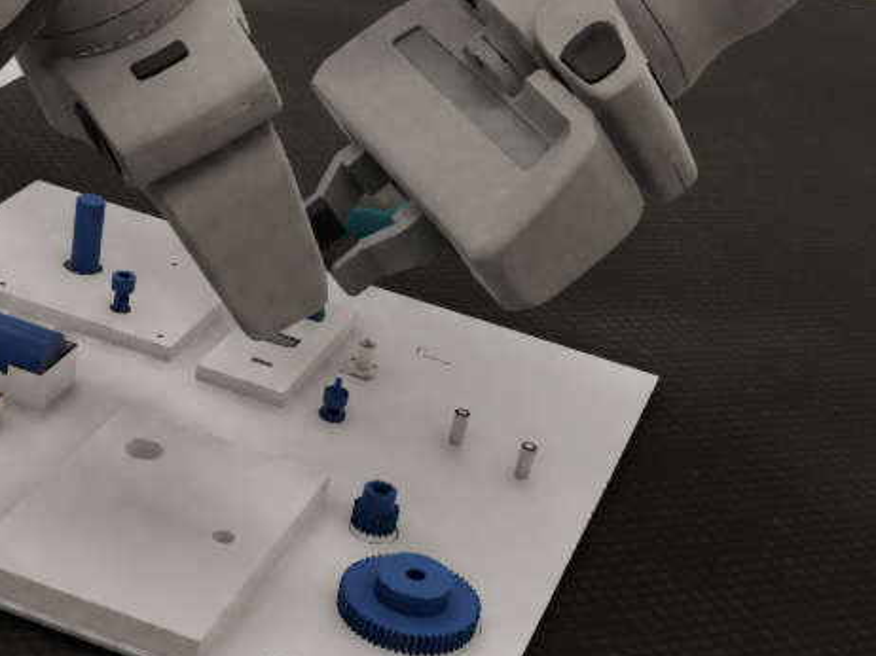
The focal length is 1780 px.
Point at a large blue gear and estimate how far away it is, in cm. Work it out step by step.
Location: (425, 603)
Endpoints: (337, 589), (479, 618)
Size in the image = √((479 − 337)² + (618 − 589)²) = 145 px
Real size ≈ 6.0 cm
Depth = focal length × real size ÷ size in the image = 1780 × 6.0 ÷ 145 = 73.7 cm
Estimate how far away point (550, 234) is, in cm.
69.8
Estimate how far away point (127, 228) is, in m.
1.02
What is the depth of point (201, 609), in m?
0.71
